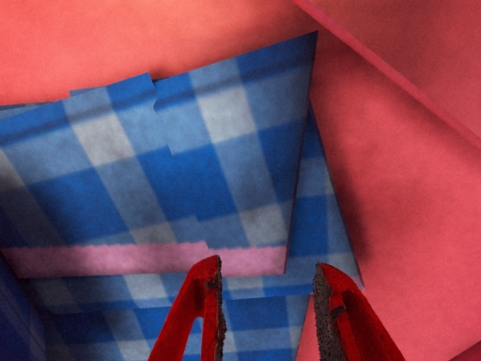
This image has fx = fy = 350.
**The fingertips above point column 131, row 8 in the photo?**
No

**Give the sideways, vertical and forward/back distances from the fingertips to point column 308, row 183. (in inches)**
0.5 inches right, then 0.8 inches up, then 1.0 inches forward

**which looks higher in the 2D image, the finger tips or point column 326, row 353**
The finger tips

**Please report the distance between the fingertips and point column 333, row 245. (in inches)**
1.5 inches

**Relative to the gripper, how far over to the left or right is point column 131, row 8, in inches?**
1.7 inches left

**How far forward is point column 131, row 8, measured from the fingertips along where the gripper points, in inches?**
1.4 inches

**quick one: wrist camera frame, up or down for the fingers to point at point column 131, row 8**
Up

